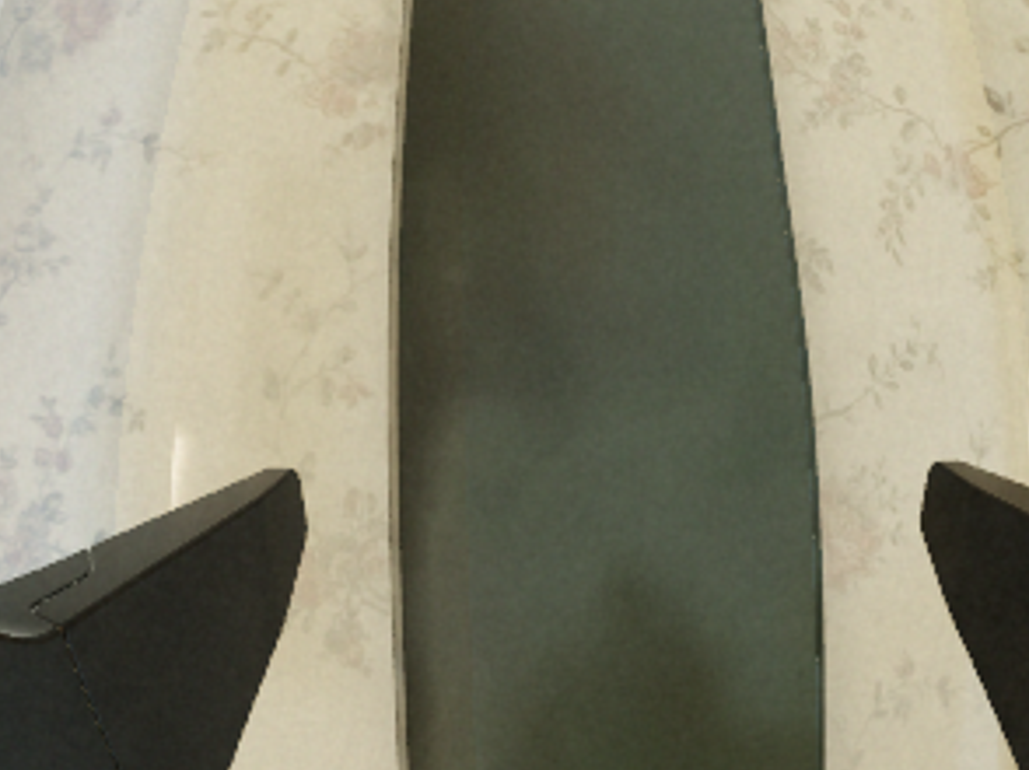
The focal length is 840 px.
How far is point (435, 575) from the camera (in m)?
0.225
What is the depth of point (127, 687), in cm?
6.6
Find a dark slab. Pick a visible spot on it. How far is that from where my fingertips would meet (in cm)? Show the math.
Where the fingertips would meet: at (620, 506), depth ≈ 11.0 cm
Dark slab: at (687, 726), depth ≈ 22.6 cm
Forward = object depth − fingertip depth = 22.6 − 11.0 = 11.6 cm
Right of the fingertips ≈ 3.0 cm
Down from the fingertips ≈ 8.3 cm
Total distance = √(forward² + right² + down²) = √(11.6² + 3.0² + 8.3²) = 14.6 cm
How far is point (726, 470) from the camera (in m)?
0.242
